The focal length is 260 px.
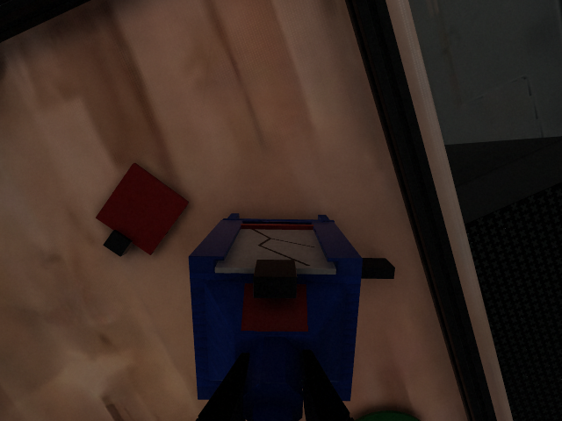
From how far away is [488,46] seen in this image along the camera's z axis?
0.961m

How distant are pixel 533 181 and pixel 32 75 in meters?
0.621

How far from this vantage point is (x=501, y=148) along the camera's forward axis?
46.5 cm

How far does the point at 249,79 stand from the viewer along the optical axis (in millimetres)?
212

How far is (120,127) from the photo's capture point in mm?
220

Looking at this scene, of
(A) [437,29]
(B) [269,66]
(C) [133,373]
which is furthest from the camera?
(A) [437,29]

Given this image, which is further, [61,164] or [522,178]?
[522,178]

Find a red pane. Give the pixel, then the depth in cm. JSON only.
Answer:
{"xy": [140, 202], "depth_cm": 22.8}

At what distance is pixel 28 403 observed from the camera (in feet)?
0.911

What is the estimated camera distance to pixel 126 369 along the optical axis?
0.268m

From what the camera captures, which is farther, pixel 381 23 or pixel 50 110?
pixel 50 110

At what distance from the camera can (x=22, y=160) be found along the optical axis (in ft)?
0.741

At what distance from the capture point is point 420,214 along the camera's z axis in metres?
0.213

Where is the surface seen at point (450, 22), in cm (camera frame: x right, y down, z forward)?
(61.4, -68.4, 94.5)

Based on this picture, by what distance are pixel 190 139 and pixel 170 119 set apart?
0.073ft

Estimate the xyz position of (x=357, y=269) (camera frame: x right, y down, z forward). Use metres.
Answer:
(0.037, 0.029, 0.126)

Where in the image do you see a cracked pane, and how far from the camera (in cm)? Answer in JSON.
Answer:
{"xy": [273, 273], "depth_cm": 10.9}

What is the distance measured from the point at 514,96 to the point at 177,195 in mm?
1315

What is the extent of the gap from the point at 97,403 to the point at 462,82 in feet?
4.352
